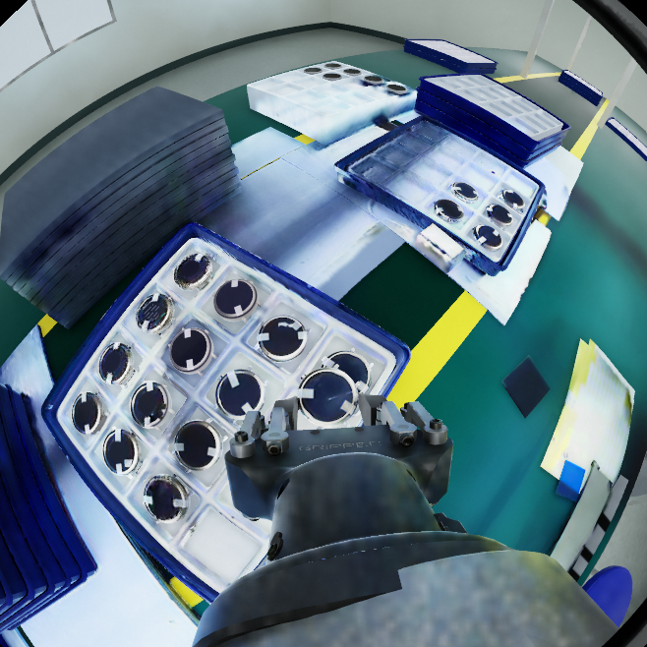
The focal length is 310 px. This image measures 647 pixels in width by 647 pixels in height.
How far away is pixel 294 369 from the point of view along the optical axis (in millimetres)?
272

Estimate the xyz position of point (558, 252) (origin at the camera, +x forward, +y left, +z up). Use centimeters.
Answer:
(40.1, -39.0, 12.3)

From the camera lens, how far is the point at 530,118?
47.9 cm

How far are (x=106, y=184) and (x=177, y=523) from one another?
13.94 inches

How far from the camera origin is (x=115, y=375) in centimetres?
25.3

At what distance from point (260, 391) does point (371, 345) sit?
10.5cm

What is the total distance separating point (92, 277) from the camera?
1.055 ft

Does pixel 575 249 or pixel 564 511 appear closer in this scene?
pixel 564 511

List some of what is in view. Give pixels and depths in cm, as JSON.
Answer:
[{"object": "white paper", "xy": [600, 408], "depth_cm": 28.8}, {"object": "white compartment tray", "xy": [303, 106], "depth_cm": 45.2}, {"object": "pale blue sheet", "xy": [310, 155], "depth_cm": 47.2}, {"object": "dark square card", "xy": [529, 394], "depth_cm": 30.1}]

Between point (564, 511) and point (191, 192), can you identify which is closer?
point (564, 511)

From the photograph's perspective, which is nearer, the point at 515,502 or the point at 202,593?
the point at 202,593

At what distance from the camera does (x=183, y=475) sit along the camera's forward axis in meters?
0.220

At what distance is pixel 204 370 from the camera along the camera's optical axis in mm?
271

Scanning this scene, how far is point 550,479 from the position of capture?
0.258 meters

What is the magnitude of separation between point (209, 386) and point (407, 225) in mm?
324

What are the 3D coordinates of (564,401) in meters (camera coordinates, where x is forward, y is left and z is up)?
(0.297, -0.306, -0.096)

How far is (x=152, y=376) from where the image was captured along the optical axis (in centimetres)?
26.7

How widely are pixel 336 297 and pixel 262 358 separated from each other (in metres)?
0.126
